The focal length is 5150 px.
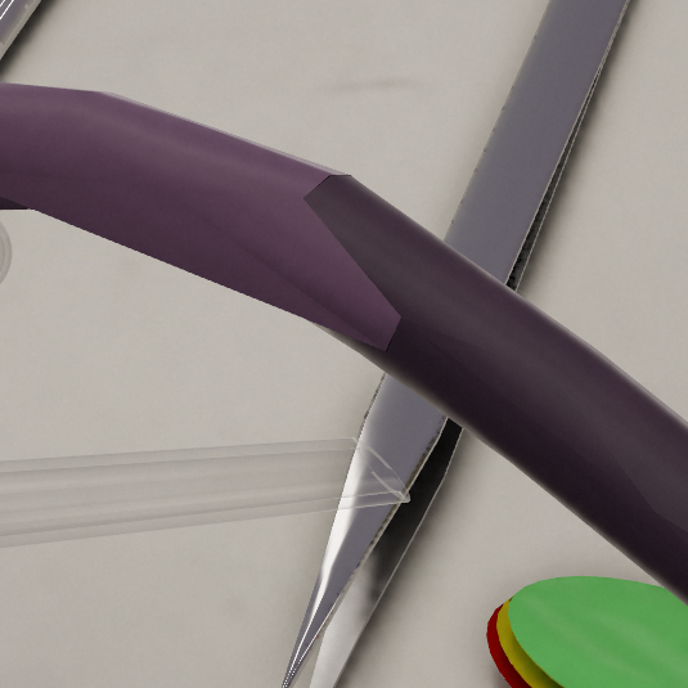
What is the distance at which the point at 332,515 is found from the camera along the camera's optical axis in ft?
1.918

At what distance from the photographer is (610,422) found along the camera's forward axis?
9.54 inches

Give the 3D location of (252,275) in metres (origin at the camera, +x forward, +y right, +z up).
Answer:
(0.249, -0.004, 0.003)

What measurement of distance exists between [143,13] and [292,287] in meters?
0.394

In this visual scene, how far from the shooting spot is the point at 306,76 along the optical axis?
2.064 feet

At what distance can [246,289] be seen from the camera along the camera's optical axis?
25.0cm

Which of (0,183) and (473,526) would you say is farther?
(473,526)

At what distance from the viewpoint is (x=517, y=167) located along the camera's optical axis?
1.994 ft

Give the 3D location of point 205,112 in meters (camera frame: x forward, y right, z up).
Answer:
(0.627, -0.017, 0.028)

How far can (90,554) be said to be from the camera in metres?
0.585

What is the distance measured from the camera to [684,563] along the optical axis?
24.1cm

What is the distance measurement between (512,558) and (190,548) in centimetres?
3.7

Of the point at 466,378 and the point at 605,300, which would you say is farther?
the point at 605,300

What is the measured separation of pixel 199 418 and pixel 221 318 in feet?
0.050

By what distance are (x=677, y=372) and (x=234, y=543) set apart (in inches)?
2.16

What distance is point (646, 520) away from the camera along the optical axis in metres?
0.241

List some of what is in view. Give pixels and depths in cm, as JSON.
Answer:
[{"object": "metal tweezers", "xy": [500, 203], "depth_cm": 60.4}]
